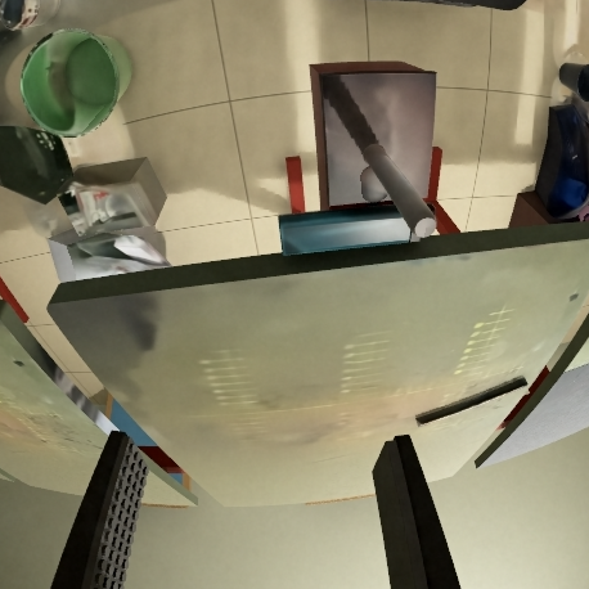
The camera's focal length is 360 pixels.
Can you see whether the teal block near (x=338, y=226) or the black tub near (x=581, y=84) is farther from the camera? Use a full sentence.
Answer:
In this photo, of the teal block near (x=338, y=226) and the black tub near (x=581, y=84), the more distant one is the black tub.
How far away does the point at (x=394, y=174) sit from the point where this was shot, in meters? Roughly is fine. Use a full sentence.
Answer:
Looking through the camera, the point at (x=394, y=174) is about 0.13 meters away.
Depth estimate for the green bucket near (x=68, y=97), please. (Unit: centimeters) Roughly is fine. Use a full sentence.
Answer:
From the viewpoint of this photo, the green bucket near (x=68, y=97) is 76 centimeters away.
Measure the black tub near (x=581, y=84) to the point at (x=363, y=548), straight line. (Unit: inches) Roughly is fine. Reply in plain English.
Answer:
Straight-line distance, the black tub near (x=581, y=84) to the point at (x=363, y=548): 80 inches.
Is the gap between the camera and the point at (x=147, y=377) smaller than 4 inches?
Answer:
no
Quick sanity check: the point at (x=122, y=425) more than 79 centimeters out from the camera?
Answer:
yes
